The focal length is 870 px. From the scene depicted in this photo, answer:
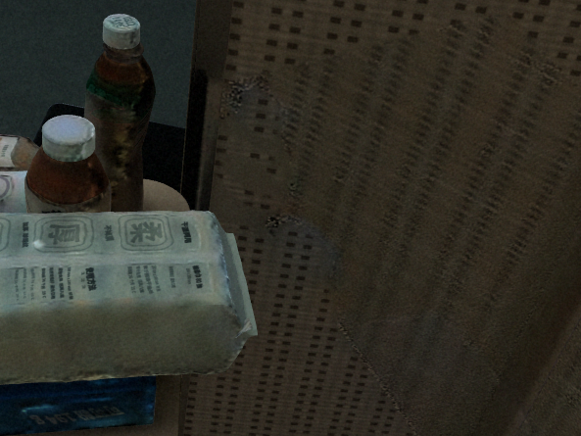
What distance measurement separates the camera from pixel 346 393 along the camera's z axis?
1.321m

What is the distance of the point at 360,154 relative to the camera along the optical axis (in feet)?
3.350

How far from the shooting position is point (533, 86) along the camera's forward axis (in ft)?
3.133

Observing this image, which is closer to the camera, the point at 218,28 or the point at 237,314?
the point at 237,314

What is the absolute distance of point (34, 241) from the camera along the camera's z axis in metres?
0.633

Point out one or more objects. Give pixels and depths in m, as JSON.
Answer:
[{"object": "white tissue pack", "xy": [1, 316], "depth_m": 0.587}]

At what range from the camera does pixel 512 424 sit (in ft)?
4.383

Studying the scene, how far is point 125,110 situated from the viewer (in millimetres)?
752

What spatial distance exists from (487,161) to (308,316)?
1.132 ft

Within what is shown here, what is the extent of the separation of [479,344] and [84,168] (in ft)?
2.440

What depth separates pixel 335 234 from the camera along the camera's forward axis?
1.105 meters

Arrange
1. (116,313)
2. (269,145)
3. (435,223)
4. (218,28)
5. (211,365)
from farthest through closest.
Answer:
(435,223) > (269,145) > (218,28) > (211,365) > (116,313)

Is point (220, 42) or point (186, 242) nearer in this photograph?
point (186, 242)

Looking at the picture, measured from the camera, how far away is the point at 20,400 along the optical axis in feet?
2.086

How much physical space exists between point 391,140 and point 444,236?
0.557 feet

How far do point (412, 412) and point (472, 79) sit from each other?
23.88 inches

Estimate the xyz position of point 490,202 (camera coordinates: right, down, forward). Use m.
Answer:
(0.246, -0.019, 1.066)

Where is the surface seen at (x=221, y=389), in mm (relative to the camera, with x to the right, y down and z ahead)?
(-103, 258, 1317)
